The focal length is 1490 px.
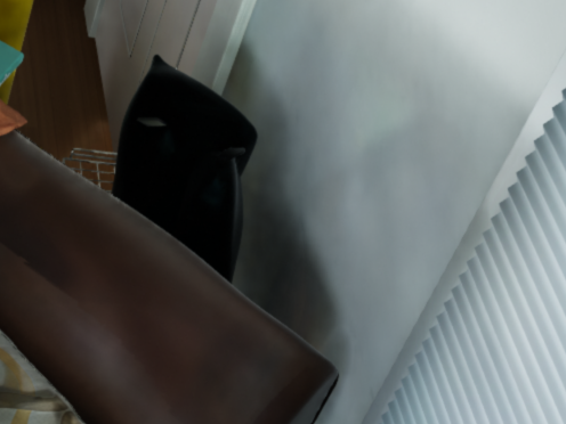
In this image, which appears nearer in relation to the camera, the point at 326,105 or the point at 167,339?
the point at 167,339

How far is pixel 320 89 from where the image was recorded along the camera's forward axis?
2197 mm

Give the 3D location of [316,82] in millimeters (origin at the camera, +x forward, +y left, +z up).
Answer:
(2213, -50, 193)

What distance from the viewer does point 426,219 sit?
1818 millimetres

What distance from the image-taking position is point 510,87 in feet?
5.419

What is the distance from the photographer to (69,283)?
73.00 inches

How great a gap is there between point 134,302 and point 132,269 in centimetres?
4.4

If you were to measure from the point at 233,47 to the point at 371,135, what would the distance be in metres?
0.632

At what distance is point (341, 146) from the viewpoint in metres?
2.095

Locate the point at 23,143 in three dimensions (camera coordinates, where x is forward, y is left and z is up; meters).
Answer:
(1.973, 0.345, 0.092)

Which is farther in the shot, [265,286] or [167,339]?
[265,286]

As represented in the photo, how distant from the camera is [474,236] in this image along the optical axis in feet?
5.279

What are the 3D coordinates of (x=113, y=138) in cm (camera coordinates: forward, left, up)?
(335.1, 38.2, 16.6)

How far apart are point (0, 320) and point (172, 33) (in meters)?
1.214

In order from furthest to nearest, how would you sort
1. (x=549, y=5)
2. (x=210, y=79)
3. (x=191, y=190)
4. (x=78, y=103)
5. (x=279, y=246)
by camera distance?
1. (x=78, y=103)
2. (x=210, y=79)
3. (x=279, y=246)
4. (x=191, y=190)
5. (x=549, y=5)

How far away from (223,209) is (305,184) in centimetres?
15.1

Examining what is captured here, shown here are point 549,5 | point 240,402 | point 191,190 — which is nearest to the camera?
point 549,5

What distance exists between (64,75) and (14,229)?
167.3 centimetres

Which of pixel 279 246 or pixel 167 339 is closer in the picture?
pixel 167 339

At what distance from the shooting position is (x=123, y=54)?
3.340 meters

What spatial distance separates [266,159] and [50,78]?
1.234m

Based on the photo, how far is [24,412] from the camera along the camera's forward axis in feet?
5.662

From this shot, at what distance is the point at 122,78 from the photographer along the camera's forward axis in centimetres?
332.7
